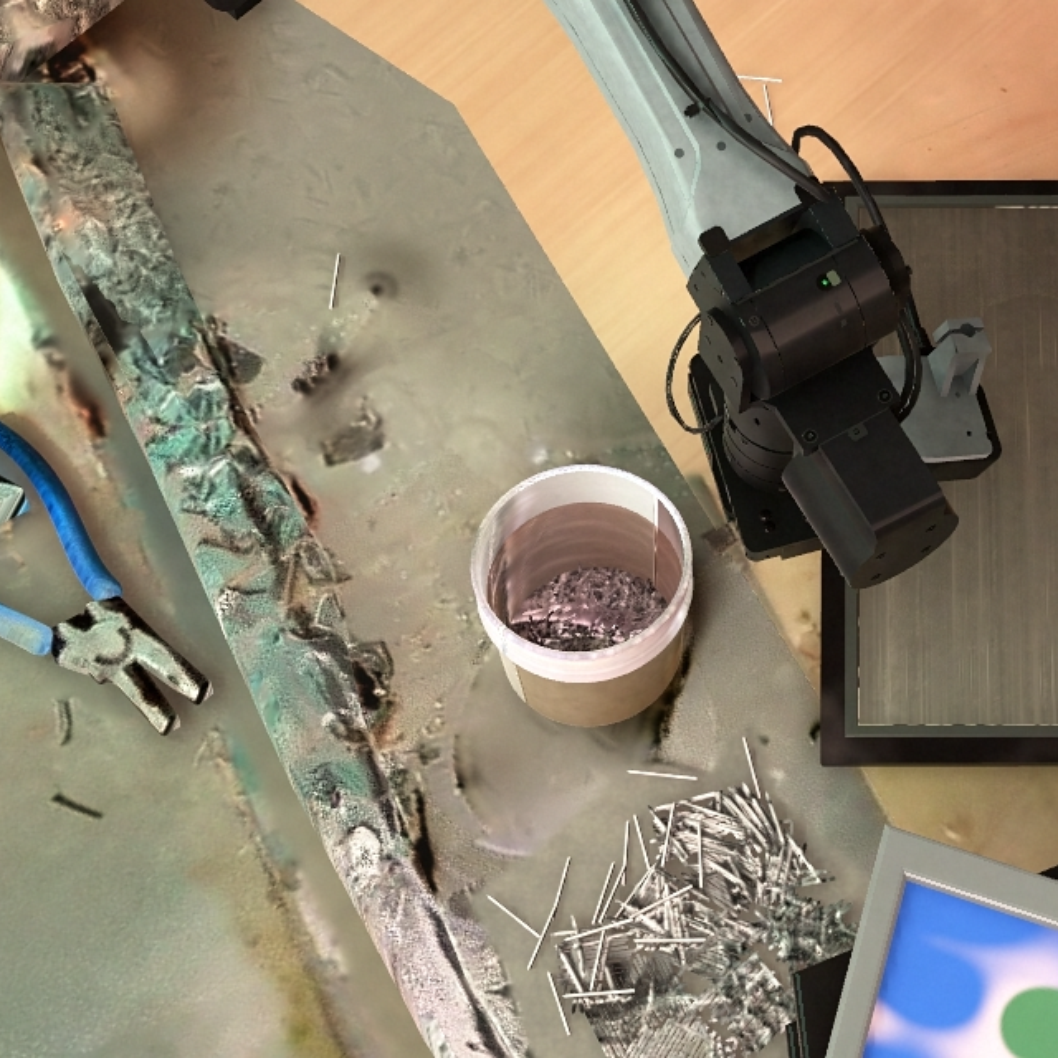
1. Is the round open tub near (640, 668) more than 0.69 ft wide, edge to edge?
No
2. What distance is the blue handled pliers from the camera at? Tell me briefly.
Approximately 7.0 ft.
